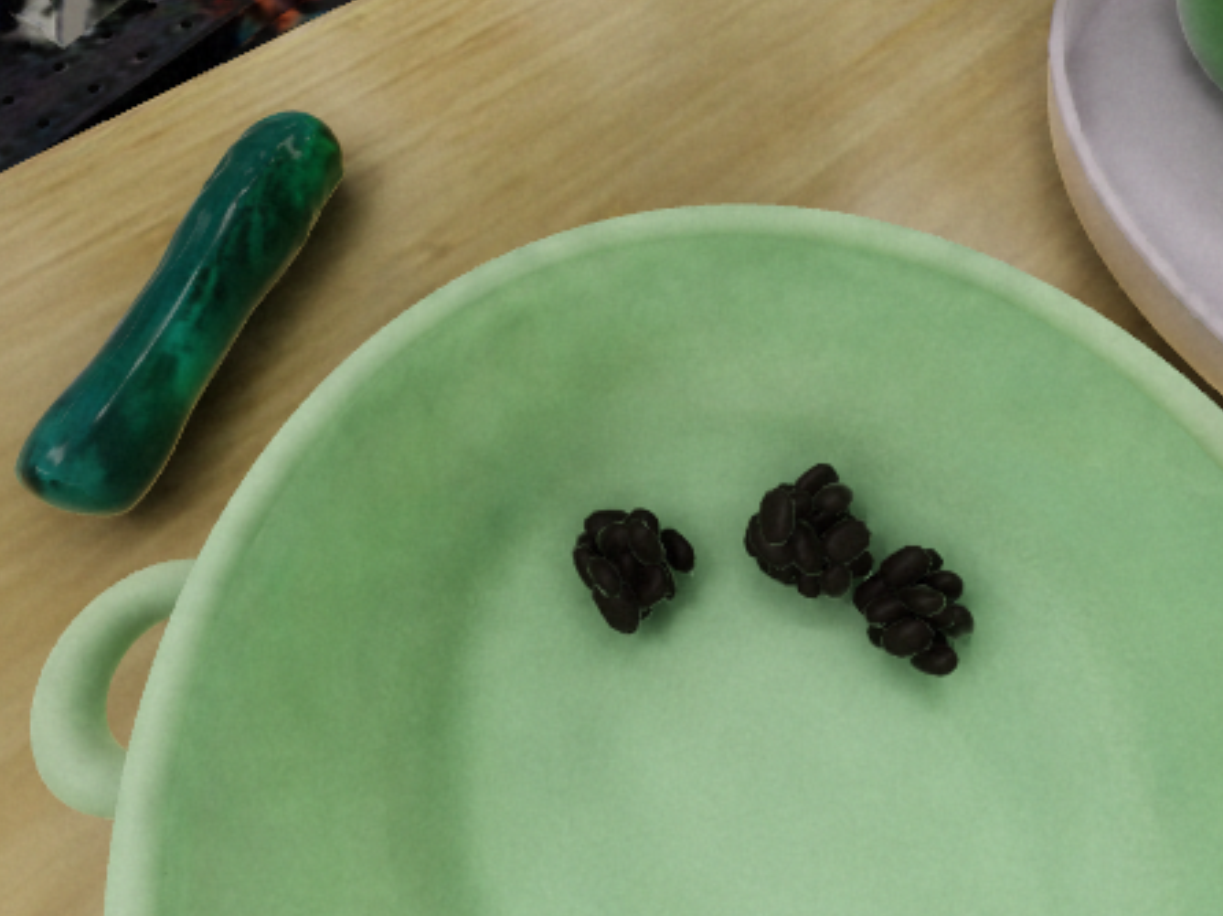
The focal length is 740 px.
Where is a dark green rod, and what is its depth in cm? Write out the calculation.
Pixel: (135, 426)
Edge pixels: (57, 509), (318, 118)
Apparent span = sqrt((318 - 57)**2 + (509 - 118)**2) = 470 px
Real span ~ 10.3 cm
Distance = focal length * real span / apparent span = 740 * 10.3 / 470 = 16.2 cm
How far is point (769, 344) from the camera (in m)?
0.151
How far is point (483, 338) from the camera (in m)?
0.130
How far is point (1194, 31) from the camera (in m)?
0.198
